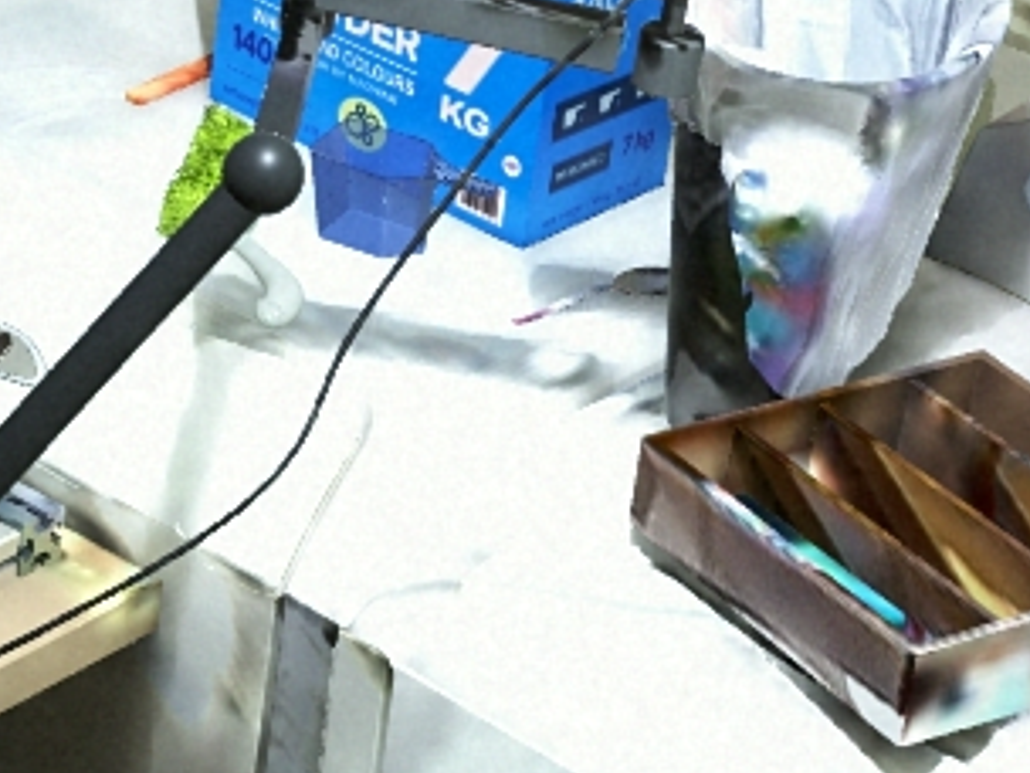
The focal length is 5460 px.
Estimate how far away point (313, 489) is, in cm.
349.2
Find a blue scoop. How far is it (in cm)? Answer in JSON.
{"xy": [387, 167], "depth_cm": 368.7}
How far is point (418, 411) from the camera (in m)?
3.510
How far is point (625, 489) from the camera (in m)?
3.430
